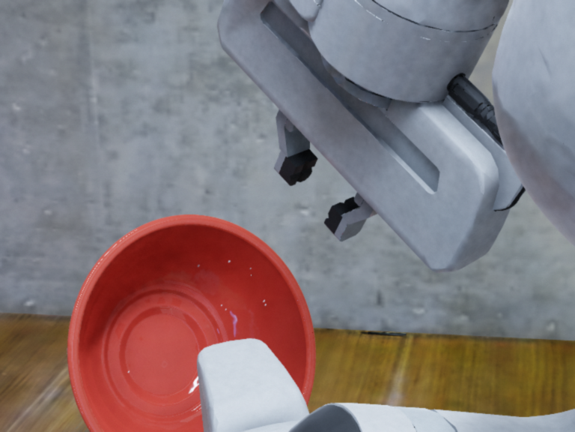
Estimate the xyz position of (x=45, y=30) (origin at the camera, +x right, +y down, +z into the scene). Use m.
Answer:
(-0.268, -0.205, 1.284)

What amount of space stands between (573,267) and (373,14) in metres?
0.77

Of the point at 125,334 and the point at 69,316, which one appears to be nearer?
the point at 125,334

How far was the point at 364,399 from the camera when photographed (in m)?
1.14

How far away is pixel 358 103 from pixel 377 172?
0.121 feet

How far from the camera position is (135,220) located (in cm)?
132.6

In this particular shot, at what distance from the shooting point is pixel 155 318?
2.415 feet

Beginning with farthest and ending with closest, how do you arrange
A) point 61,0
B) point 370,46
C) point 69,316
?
point 69,316 → point 61,0 → point 370,46

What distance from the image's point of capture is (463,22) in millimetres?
533

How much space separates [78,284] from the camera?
1.36 metres

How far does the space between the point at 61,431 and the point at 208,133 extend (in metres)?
0.37

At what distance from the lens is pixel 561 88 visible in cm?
32.1

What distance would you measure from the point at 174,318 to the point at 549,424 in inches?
11.89

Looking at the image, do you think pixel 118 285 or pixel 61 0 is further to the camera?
pixel 61 0

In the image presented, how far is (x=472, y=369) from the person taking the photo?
1.20m

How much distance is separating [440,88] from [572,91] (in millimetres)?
249

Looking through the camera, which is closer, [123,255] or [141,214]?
[123,255]

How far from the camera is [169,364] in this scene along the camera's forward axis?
0.74 meters

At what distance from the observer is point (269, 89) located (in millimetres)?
647

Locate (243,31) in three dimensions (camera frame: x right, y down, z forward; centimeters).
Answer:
(-2.4, -10.3, 64.8)

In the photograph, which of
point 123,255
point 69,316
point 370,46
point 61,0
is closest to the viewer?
point 370,46

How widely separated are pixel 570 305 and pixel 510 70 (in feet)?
3.12

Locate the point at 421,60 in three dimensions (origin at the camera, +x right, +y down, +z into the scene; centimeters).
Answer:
(6.3, -7.3, 54.6)
